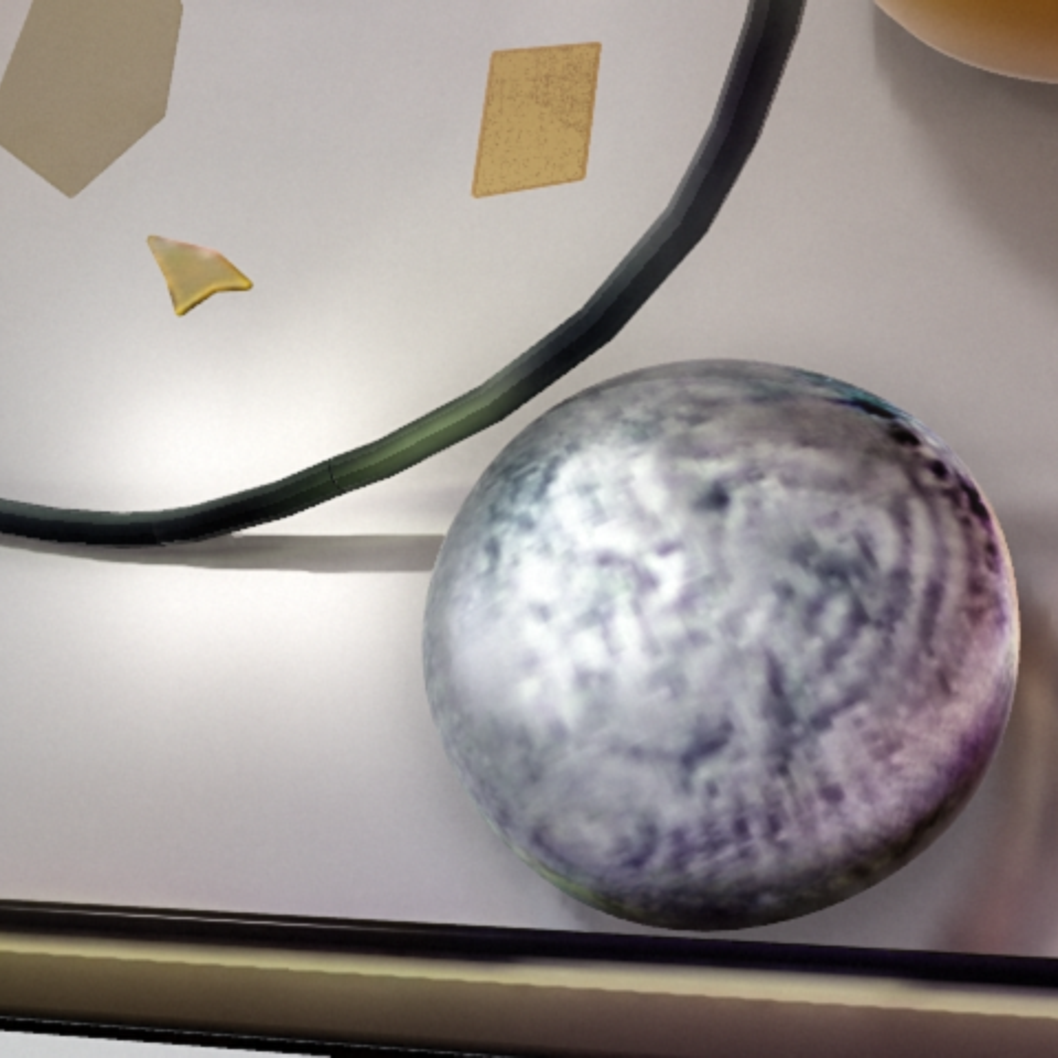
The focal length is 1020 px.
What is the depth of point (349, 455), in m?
0.162
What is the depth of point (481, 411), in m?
0.153
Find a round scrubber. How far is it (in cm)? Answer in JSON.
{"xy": [655, 679], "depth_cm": 12.4}
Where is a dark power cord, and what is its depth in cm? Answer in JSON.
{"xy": [761, 38], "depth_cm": 11.8}
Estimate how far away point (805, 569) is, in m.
0.126
